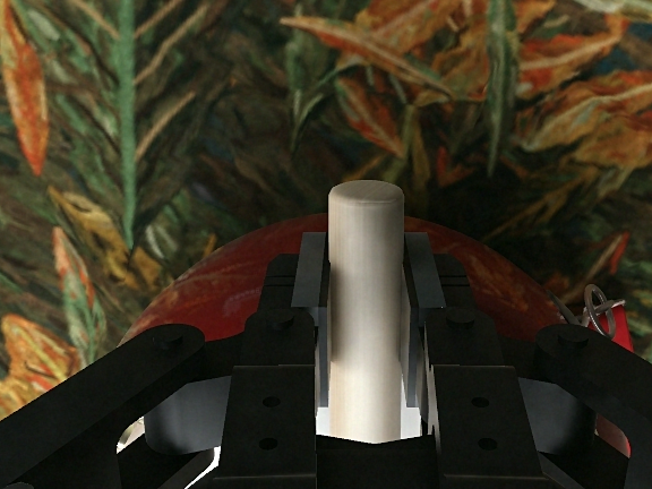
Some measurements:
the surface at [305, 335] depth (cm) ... 13.8
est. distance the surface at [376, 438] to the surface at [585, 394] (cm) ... 5.9
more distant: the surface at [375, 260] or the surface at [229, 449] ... surface at [375, 260]
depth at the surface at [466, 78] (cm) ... 29.4
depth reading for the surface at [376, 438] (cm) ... 17.4
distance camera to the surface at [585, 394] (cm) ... 12.6
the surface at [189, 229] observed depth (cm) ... 31.8
